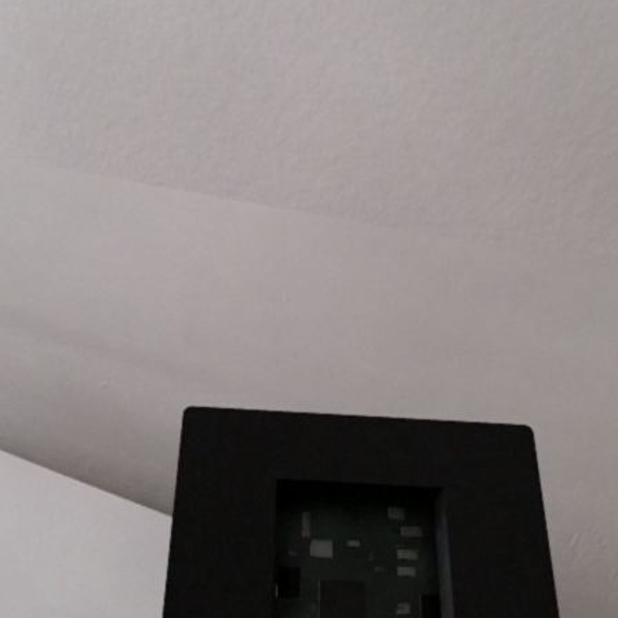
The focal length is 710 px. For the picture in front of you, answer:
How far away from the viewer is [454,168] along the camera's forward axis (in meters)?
0.41

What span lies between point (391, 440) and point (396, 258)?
1.173ft

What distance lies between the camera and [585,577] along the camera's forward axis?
475 millimetres

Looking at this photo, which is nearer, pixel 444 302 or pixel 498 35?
pixel 498 35

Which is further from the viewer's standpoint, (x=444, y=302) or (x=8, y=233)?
(x=8, y=233)

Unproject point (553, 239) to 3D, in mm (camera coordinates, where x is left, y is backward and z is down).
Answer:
(-133, -402, -36)

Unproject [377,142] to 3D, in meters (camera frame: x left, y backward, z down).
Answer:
(-0.038, -0.423, -0.094)

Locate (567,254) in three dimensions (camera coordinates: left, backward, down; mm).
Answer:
(-140, -402, -28)

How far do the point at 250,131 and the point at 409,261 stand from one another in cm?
12.7

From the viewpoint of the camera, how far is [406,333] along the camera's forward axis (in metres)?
0.46

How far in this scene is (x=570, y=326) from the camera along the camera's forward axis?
1.365ft

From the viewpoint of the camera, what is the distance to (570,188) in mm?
389

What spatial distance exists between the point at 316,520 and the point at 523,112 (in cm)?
33.6

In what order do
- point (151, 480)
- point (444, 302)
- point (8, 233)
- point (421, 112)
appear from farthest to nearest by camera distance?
point (151, 480)
point (8, 233)
point (444, 302)
point (421, 112)

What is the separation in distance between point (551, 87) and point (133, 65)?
0.26 meters

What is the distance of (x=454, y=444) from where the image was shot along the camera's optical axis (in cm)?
9.4

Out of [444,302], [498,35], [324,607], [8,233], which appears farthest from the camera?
[8,233]

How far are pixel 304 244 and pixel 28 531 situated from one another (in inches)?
12.62

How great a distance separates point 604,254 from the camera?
394 millimetres

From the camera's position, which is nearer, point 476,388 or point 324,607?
point 324,607

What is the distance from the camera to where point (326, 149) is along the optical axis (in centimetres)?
43.8

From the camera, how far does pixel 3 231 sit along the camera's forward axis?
0.58 metres
